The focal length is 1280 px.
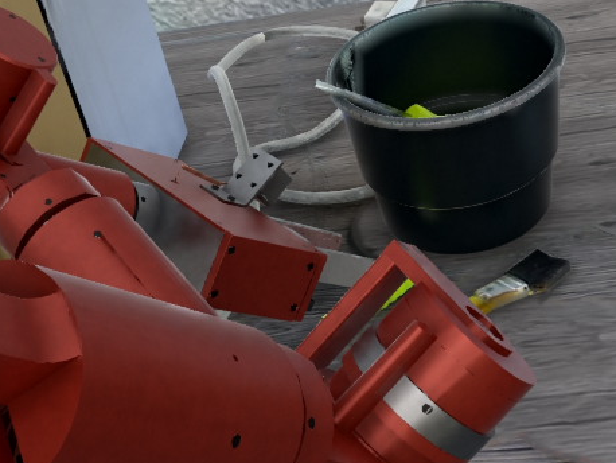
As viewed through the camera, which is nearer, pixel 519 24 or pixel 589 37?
pixel 519 24

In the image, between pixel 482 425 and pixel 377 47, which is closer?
pixel 482 425

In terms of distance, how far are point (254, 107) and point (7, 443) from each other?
826mm

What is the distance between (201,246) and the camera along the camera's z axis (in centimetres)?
69.3

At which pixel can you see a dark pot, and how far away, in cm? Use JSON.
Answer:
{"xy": [488, 143], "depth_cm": 84.5}

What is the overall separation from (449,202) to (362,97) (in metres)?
0.103

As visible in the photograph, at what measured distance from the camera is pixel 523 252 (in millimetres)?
906

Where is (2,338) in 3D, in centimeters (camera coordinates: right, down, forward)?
(-7.5, 2.6, 31.4)

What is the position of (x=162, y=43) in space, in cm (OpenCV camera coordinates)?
(-14.8, -19.0, 129.2)

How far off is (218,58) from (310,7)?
2.103 feet

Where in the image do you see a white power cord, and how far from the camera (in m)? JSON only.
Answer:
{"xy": [227, 98], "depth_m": 0.960}

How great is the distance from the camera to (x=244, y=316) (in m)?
0.914

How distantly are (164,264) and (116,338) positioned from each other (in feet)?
0.759

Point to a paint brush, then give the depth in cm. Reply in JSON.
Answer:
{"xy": [531, 277], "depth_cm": 86.5}

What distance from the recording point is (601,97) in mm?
1044

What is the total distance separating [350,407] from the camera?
0.486m

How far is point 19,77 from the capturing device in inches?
23.64

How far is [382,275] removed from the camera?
1.708 ft

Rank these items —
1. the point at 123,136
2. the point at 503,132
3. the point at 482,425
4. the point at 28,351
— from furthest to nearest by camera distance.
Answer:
the point at 123,136 > the point at 503,132 > the point at 482,425 > the point at 28,351

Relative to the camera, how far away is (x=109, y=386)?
335mm
